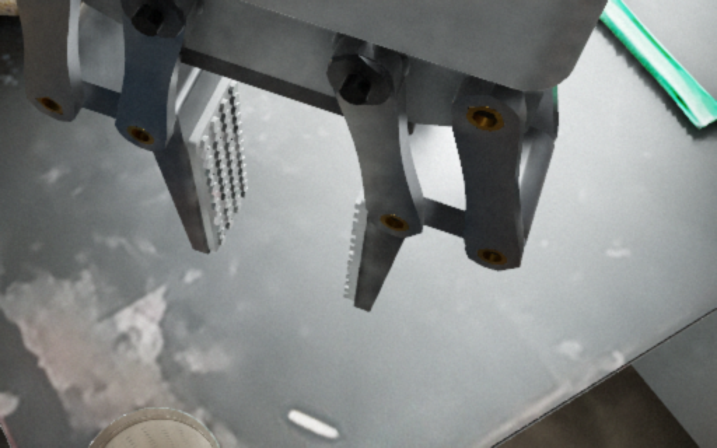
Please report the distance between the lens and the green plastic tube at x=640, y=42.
approx. 36.1 centimetres
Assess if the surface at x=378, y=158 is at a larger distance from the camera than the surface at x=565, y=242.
no
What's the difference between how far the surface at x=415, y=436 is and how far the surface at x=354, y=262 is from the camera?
approx. 8.0 centimetres
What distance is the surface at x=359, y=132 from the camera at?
approx. 14.8 centimetres
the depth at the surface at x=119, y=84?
approx. 17.6 centimetres
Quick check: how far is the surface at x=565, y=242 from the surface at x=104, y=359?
approx. 16.9 centimetres
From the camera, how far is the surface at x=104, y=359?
approx. 29.2 centimetres
